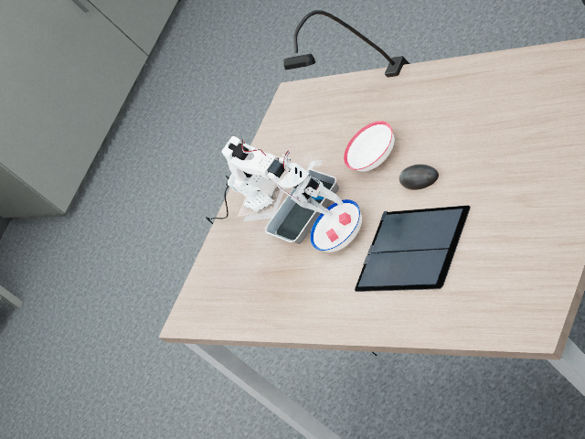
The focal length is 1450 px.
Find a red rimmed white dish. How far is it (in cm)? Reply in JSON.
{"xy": [372, 136], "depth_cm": 350.6}
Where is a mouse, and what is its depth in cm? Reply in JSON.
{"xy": [420, 180], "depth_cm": 327.4}
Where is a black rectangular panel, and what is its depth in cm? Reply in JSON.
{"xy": [405, 246], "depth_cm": 320.3}
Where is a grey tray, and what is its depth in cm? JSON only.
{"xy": [287, 208], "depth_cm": 356.3}
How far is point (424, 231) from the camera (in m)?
3.19
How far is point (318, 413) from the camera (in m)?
4.22
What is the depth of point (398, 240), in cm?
323.0
